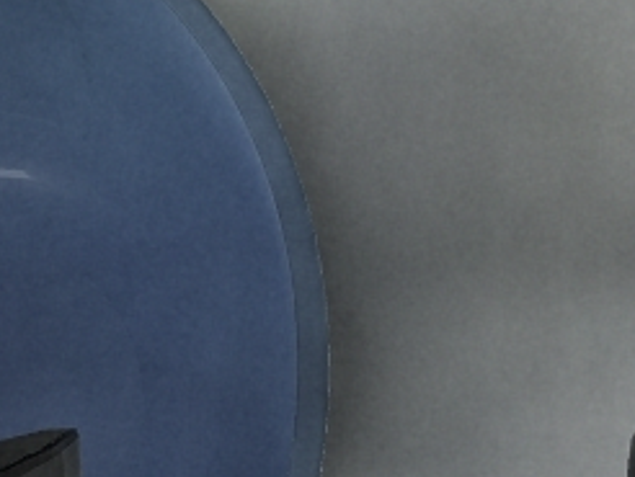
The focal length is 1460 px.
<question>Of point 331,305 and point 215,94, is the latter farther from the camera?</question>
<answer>no</answer>
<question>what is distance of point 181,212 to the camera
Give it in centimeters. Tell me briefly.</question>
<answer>Maybe 21.1 centimetres.</answer>
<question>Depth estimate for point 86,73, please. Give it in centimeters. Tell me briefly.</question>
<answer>Estimated at 21.0 centimetres.</answer>
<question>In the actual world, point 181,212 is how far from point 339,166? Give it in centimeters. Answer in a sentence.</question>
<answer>It comes to 2.6 centimetres.</answer>
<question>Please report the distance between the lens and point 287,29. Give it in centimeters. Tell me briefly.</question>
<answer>Maybe 22.6 centimetres.</answer>
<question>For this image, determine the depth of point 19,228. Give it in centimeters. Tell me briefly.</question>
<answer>22.4 centimetres, roughly.</answer>
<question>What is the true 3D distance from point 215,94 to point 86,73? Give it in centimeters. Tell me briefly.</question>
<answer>Estimated: 3.4 centimetres.</answer>
